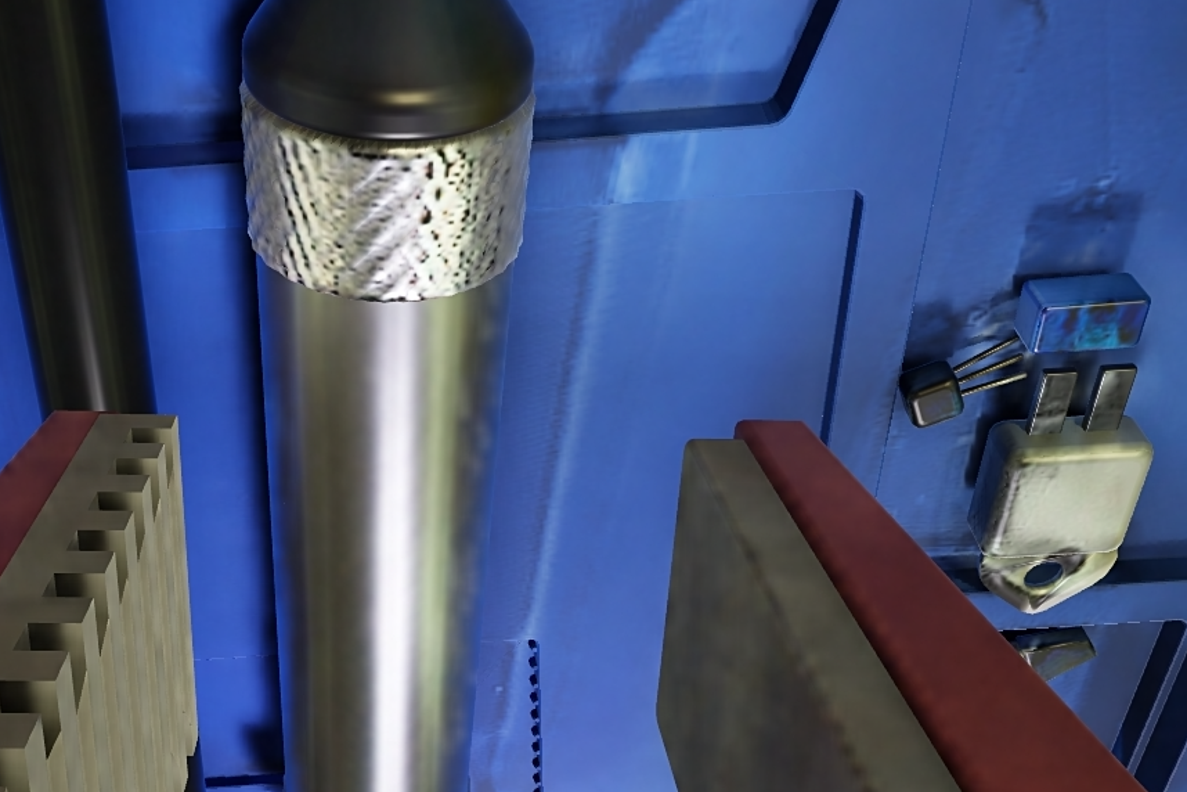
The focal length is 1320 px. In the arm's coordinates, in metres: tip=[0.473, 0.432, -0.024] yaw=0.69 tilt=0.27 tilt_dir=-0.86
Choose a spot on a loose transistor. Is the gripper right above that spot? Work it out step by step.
Loose transistor: at (930, 400)
Going straight down, the gripper lands at: (426, 371)
Offset right in the picture ≈ 0.043 m
Offset up in the picture ≈ -0.014 m
Picture right, in the arm's axes = (cos(yaw), sin(yaw)) = (cos(0.69), sin(0.69)) = (0.771, 0.637)
Picture up, in the arm's axes = (-sin(yaw), cos(yaw)) = (-0.637, 0.771)
Move = offset right × picture right + offset up × picture up = 0.043 × (0.771, 0.637) + (-0.014) × (-0.637, 0.771) = (0.042, 0.017) m
Target = tip + move = (0.473, 0.432) + (0.042, 0.017) = (0.515, 0.449) m
Distance to move = √(0.042² + 0.017²) = 0.045 m
Lined up (within 0.02 m)? 0.045 ≥ 0.02, so no
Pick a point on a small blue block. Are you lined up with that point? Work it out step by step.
Small blue block: at (1115, 321)
Going straight down, the gripper lands at: (426, 371)
Offset right in the picture ≈ 0.057 m
Offset up in the picture ≈ -0.005 m (measured parallel to the ground, though from here the point appears above the landing spot)
Picture right, in the arm's axes = (cos(yaw), sin(yaw)) = (cos(0.69), sin(0.69)) = (0.771, 0.637)
Picture up, in the arm's axes = (-sin(yaw), cos(yaw)) = (-0.637, 0.771)
Move = offset right × picture right + offset up × picture up = 0.057 × (0.771, 0.637) + (-0.005) × (-0.637, 0.771) = (0.047, 0.032) m
Target = tip + move = (0.473, 0.432) + (0.047, 0.032) = (0.520, 0.464) m
Distance to move = √(0.047² + 0.032²) = 0.057 m
Lined up (within 0.02 m)? 0.057 ≥ 0.02, so no
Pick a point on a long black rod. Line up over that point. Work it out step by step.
Long black rod: at (25, 45)
Going straight down, the gripper lands at: (426, 371)
Offset right in the picture ≈ -0.026 m
Offset up in the picture ≈ 0.019 m
Picture right, in the arm's axes = (cos(yaw), sin(yaw)) = (cos(0.69), sin(0.69)) = (0.771, 0.637)
Picture up, in the arm's axes = (-sin(yaw), cos(yaw)) = (-0.637, 0.771)
Move = offset right × picture right + offset up × picture up = -0.026 × (0.771, 0.637) + 0.019 × (-0.637, 0.771) = (-0.032, -0.002) m
Target = tip + move = (0.473, 0.432) + (-0.032, -0.002) = (0.441, 0.430) m
Distance to move = √((-0.032)² + (-0.002)²) = 0.032 m
Already lined up (within 0.02 m)? 0.032 ≥ 0.02, so no
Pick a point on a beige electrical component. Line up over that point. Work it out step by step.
Beige electrical component: at (1077, 522)
Going straight down, the gripper lands at: (426, 371)
Offset right in the picture ≈ 0.060 m
Offset up in the picture ≈ -0.025 m
Picture right, in the arm's axes = (cos(yaw), sin(yaw)) = (cos(0.69), sin(0.69)) = (0.771, 0.637)
Picture up, in the arm's axes = (-sin(yaw), cos(yaw)) = (-0.637, 0.771)
Move = offset right × picture right + offset up × picture up = 0.060 × (0.771, 0.637) + (-0.025) × (-0.637, 0.771) = (0.062, 0.019) m
Target = tip + move = (0.473, 0.432) + (0.062, 0.019) = (0.535, 0.451) m
Distance to move = √(0.062² + 0.019²) = 0.065 m
Already lined up (within 0.02 m)? 0.065 ≥ 0.02, so no
